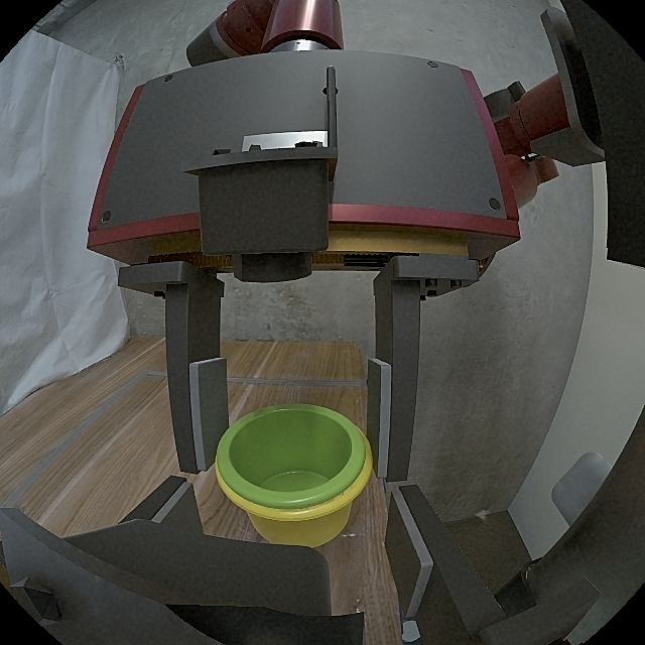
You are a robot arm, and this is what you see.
### Work out how far the small green yellow cup at [250, 458] is from the camera's viewpoint. Use meters.
0.103 meters

### What distance separates the spot at pixel [198, 74] from the camera? Use meters.
0.077 meters

### Can you tell how far the spot at pixel [168, 514] is from the camera? Use meters.
0.062 meters

### Which is at a greater distance from the camera, the small yellow green container at [277, 522] or the spot at pixel [249, 307]?
The spot at pixel [249, 307]

### Camera-to-spot at pixel [582, 215] range? Use meters.
0.579 meters

### Range to the spot at pixel [530, 562]? Use meters.
0.199 meters

### I'd like to know the distance between the small green yellow cup at [250, 458] and the small yellow green container at [277, 522]. Use meters.
0.033 meters

### Which is the more distant of the spot at pixel [250, 417] and the spot at pixel [180, 524]?
The spot at pixel [250, 417]

